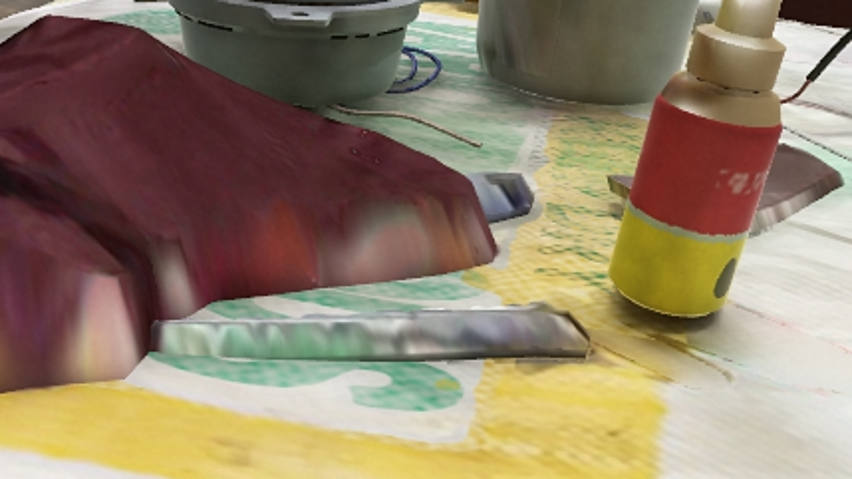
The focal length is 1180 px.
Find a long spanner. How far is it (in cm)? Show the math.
Position in the image: (547, 324)
Opposite edges: (151, 335), (585, 329)
Size in the image = sqrt((585 - 151)**2 + (335 - 329)**2) = 434 px
Actual size ~ 11.9 cm
Depth = focal length * actual size / size in the image = 1180 * 11.9 / 434 = 32.4 cm
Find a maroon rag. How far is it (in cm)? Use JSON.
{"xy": [64, 265], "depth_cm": 28.7}
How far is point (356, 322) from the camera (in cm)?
31.6
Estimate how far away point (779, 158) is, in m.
0.470
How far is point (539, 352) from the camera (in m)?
0.324
